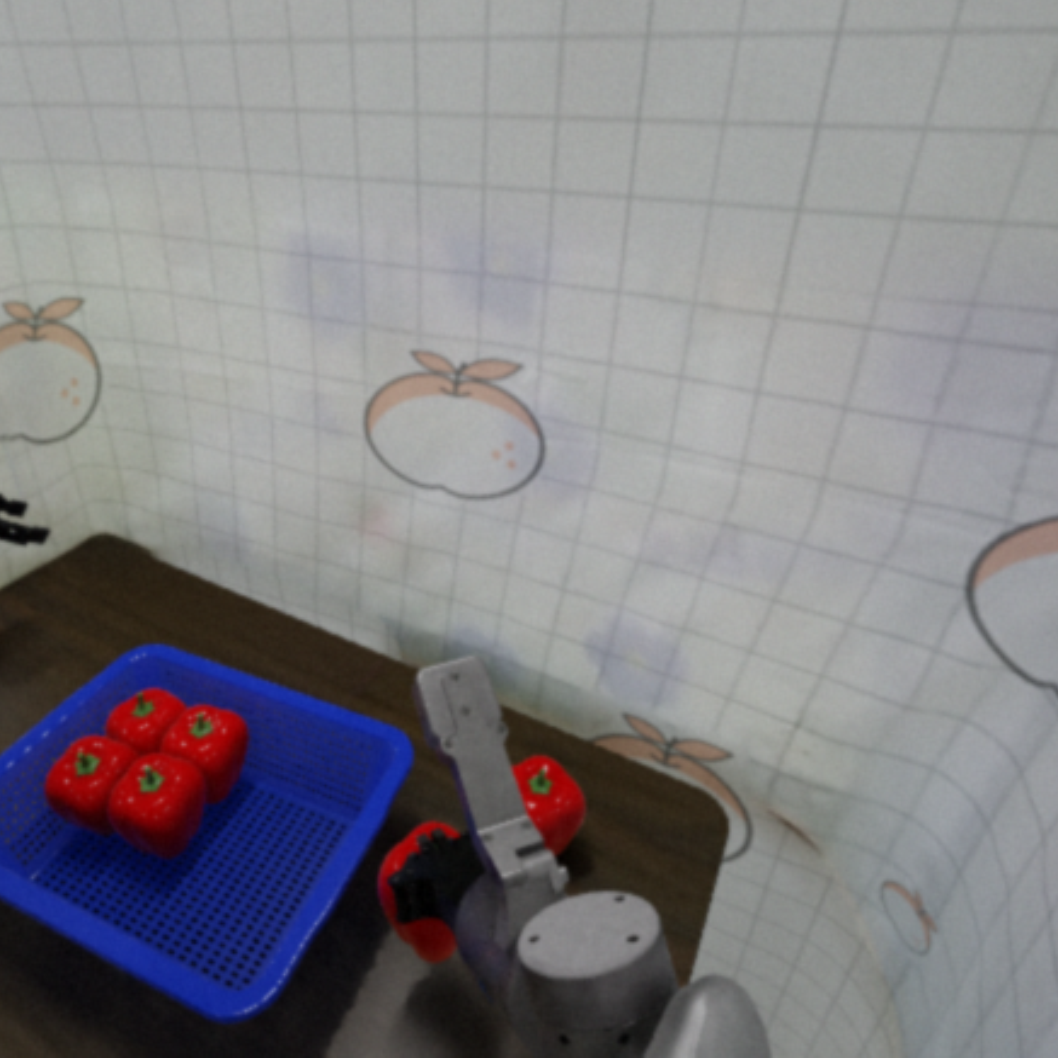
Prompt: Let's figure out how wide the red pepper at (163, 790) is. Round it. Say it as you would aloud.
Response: three inches

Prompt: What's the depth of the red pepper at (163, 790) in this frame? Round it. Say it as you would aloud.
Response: twenty-six inches

